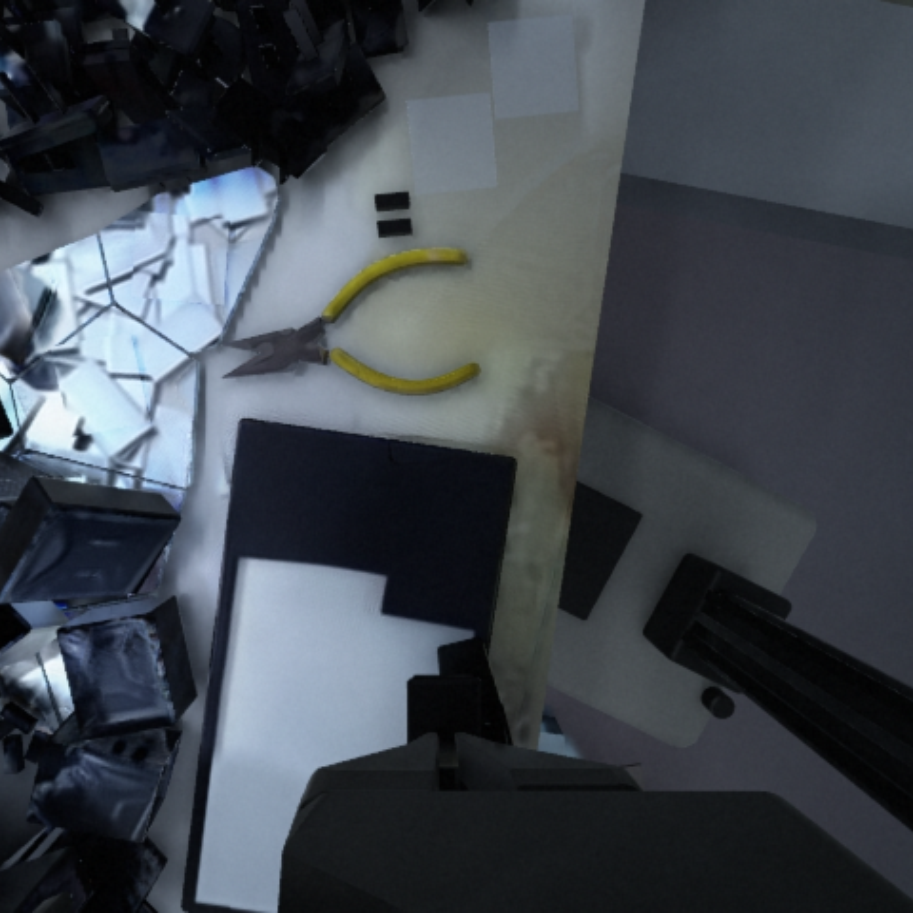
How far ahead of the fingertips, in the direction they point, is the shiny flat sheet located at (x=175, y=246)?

44 millimetres

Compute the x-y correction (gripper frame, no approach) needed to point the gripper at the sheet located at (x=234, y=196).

left by 91 millimetres / up by 215 millimetres

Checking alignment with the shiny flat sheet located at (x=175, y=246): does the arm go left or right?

left

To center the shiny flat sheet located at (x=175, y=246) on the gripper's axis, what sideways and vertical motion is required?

left by 117 millimetres / up by 192 millimetres

